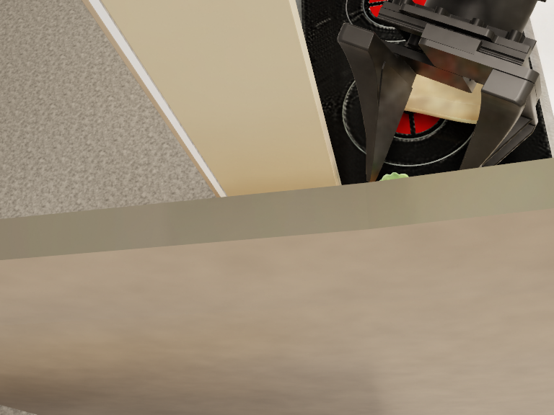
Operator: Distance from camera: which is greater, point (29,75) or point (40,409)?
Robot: Point (29,75)
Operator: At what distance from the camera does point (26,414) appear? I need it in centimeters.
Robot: 115.3 centimetres
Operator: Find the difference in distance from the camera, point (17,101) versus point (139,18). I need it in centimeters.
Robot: 128.1 centimetres
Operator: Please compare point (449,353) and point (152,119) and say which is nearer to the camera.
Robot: Point (449,353)
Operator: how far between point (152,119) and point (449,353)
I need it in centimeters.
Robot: 104.1 centimetres
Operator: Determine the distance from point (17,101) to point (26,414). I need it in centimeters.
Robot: 80.1 centimetres
